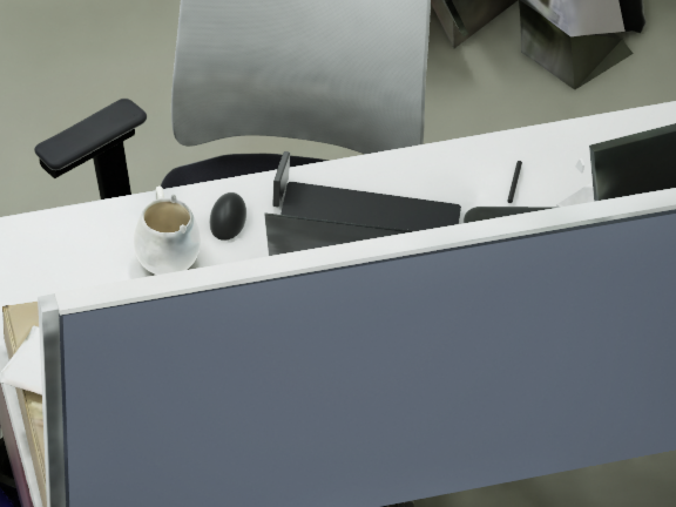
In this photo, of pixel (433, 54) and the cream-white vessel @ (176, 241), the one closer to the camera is the cream-white vessel @ (176, 241).
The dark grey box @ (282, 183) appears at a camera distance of 461 centimetres.
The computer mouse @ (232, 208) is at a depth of 456 centimetres.
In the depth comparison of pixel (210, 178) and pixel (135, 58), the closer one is pixel (210, 178).
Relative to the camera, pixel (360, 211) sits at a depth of 461 centimetres.
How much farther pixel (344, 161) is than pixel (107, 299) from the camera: 105 centimetres.
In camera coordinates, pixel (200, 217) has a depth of 460 centimetres.
